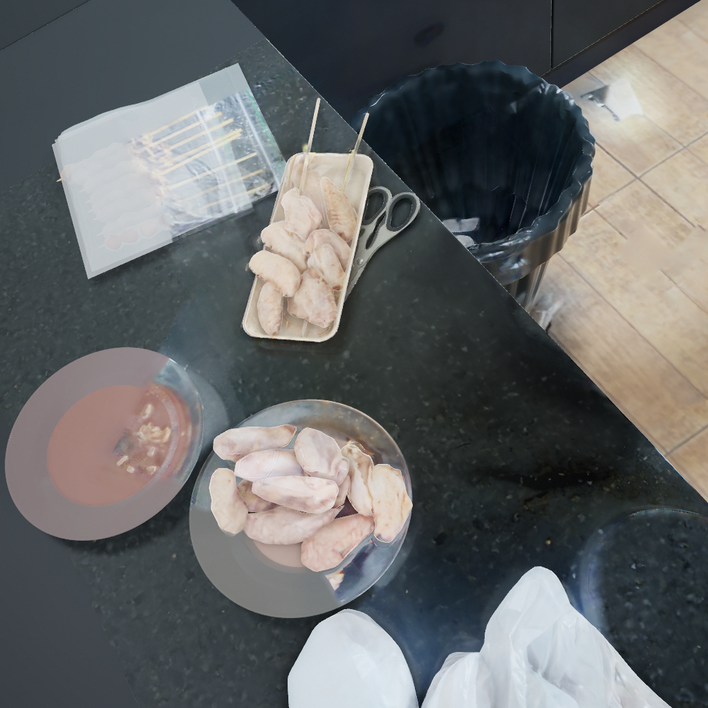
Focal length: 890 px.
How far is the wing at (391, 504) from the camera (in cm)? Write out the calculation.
Real size ~ 7.3 cm
Edges: (391, 540), (392, 468)
Size in the image = sqrt((392 - 391)**2 + (540 - 468)**2) = 72 px
Distance from the camera = focal length * real size / size in the image = 890 * 7.3 / 72 = 90.2 cm
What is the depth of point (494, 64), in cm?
178.7
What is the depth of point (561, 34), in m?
2.178
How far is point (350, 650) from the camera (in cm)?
81.5
